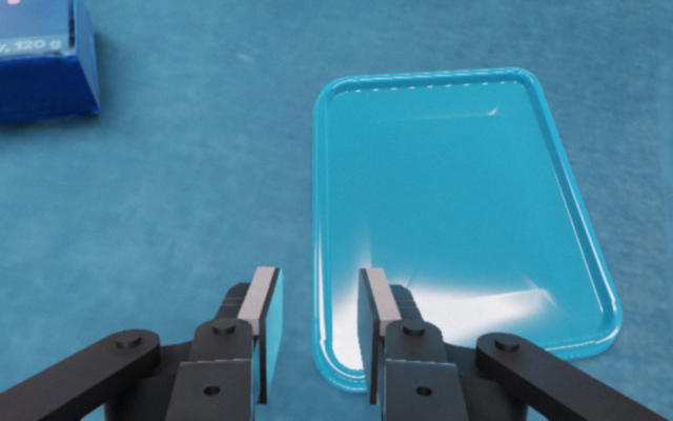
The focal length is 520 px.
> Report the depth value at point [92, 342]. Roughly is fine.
19 centimetres
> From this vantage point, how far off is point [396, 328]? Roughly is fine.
11 centimetres
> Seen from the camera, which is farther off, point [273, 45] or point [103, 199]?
point [273, 45]
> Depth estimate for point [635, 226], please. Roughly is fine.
23 centimetres
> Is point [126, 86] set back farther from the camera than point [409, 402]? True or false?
true
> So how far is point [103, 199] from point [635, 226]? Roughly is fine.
23 centimetres
